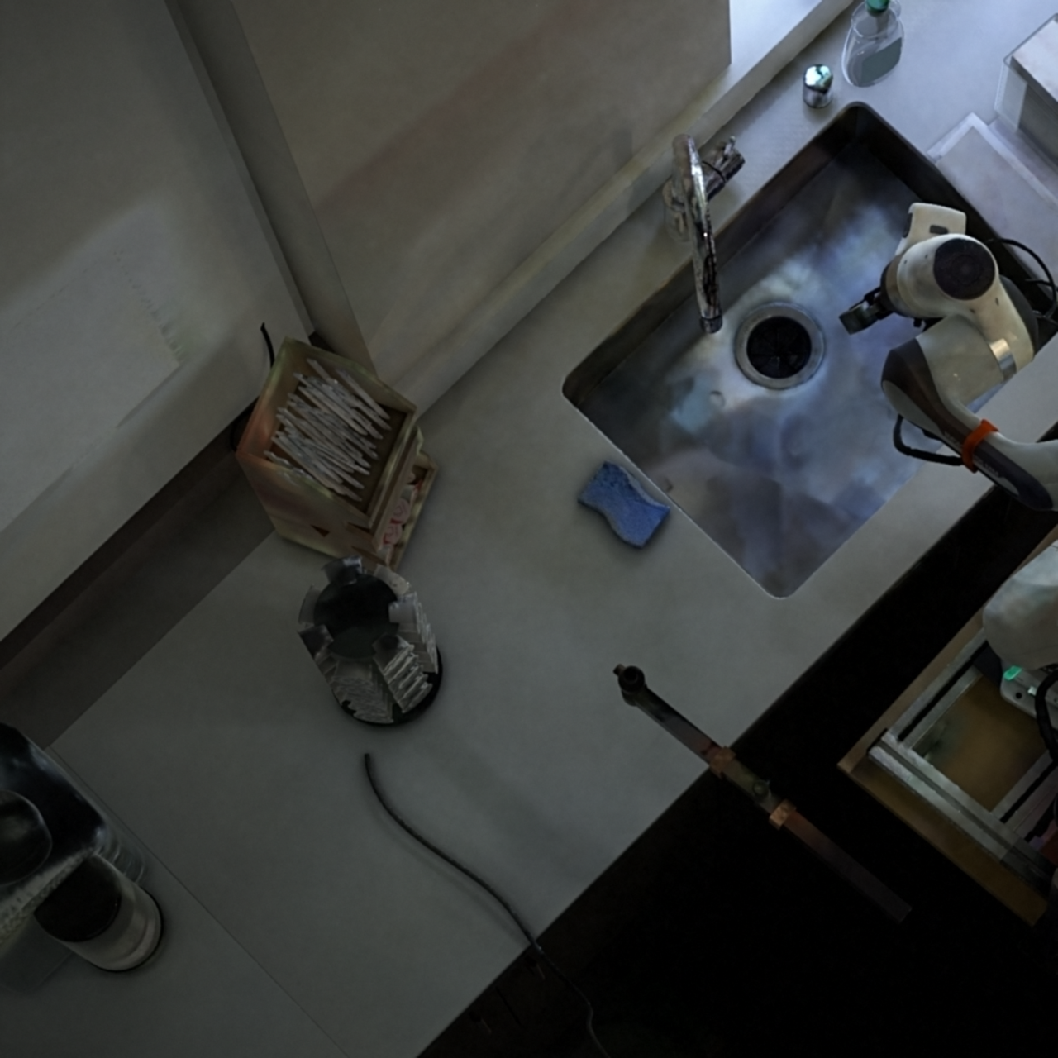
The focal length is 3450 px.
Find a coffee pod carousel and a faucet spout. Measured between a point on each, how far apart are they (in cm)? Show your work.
Coffee pod carousel: pixel (356, 643), depth ≈ 408.5 cm
Faucet spout: pixel (701, 238), depth ≈ 414.1 cm
Offset in the image plane ≈ 63.6 cm
Depth offset = 414.1 - 408.5 = 5.6 cm
Total distance = √(offset in the image plane² + depth offset²) = √(63.6² + 5.6²) = 63.8 cm
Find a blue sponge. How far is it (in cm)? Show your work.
Location: (621, 503)
Edge pixels: (592, 477), (655, 532)
Span in the image = √((655 - 592)² + (532 - 477)²) = 84 px
Actual span ≈ 10.8 cm
Distance from the camera = focal length · actual span / span in the image = 3450 · 10.8 / 84 = 443.6 cm
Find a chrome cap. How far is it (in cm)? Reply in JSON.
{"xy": [817, 86], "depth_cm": 450.8}
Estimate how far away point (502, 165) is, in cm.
407.9
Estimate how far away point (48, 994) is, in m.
4.345
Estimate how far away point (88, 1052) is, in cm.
432.4
